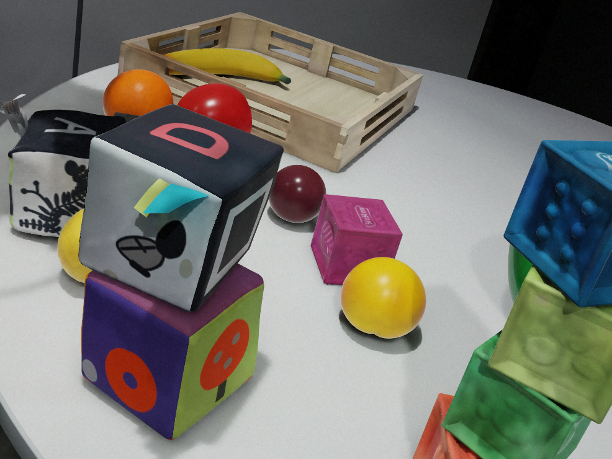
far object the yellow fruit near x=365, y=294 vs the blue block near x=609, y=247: The yellow fruit.
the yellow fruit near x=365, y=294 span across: 6.1 cm.
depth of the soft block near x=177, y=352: 35.2 cm.
